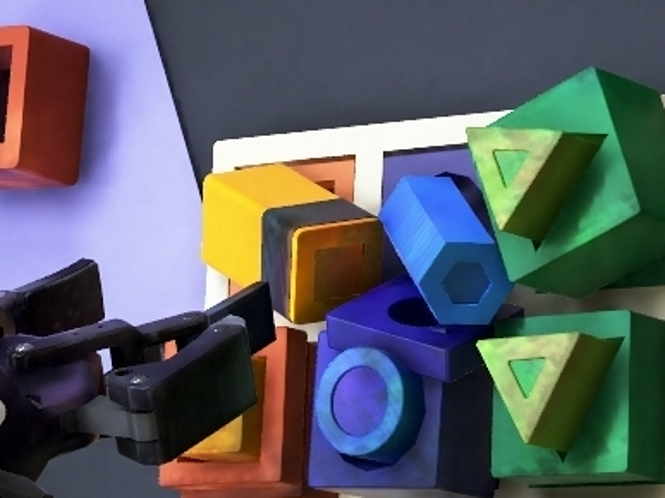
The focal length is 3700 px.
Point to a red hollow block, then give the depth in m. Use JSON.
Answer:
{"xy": [42, 138], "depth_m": 1.411}

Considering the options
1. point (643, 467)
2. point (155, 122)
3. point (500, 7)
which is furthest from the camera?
point (155, 122)

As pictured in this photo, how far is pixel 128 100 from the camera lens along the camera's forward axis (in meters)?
1.42

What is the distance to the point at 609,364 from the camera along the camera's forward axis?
1.23 meters

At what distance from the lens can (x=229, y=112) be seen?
54.86 inches

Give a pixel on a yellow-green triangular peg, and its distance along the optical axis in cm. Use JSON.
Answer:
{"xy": [511, 174], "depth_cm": 121.7}

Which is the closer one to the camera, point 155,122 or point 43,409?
point 43,409

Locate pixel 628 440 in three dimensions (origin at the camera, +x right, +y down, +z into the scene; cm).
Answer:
(9.7, 6.3, 121.6)

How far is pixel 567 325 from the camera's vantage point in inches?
48.73

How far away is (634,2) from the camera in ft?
4.24

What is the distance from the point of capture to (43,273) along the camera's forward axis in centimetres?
143.2

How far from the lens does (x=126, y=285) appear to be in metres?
1.41

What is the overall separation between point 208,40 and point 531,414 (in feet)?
0.85

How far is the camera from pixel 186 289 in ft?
4.55

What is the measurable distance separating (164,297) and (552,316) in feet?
0.67

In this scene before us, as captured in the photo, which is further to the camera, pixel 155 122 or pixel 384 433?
pixel 155 122

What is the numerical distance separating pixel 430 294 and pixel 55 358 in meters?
0.14

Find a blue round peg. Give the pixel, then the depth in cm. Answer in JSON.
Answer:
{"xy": [366, 387], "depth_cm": 125.8}

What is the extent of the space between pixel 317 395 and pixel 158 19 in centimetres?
21.5

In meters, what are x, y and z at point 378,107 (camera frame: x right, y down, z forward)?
(0.017, -0.052, 1.352)
